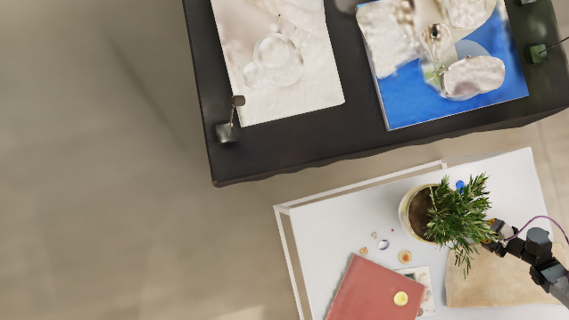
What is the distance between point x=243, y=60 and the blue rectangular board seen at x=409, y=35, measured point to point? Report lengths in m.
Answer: roughly 0.55 meters
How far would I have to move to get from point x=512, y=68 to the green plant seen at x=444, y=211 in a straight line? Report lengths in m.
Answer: roughly 0.56 meters
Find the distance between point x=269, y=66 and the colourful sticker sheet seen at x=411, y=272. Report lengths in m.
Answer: roughly 0.79 meters
